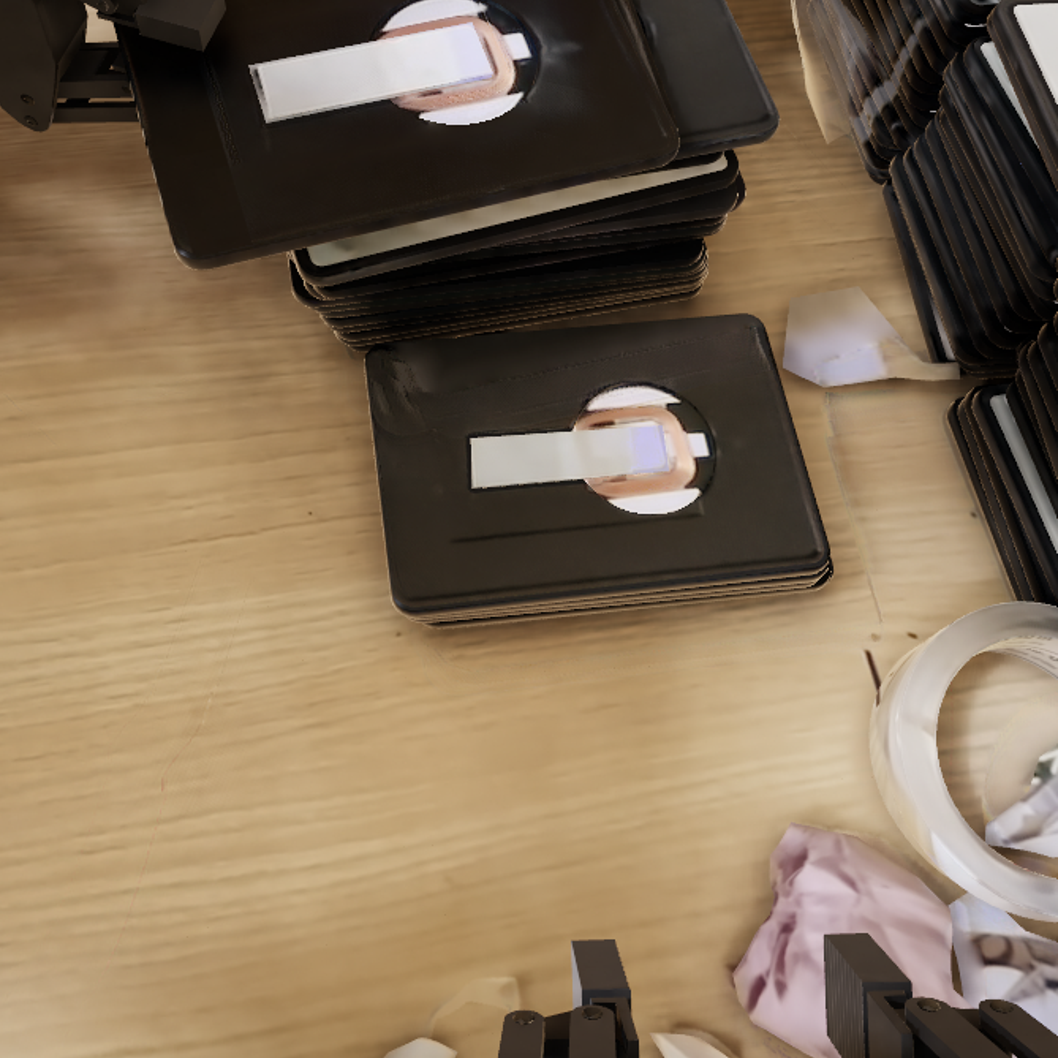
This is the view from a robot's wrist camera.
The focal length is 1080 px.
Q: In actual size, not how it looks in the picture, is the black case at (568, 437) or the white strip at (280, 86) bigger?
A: Going with the black case.
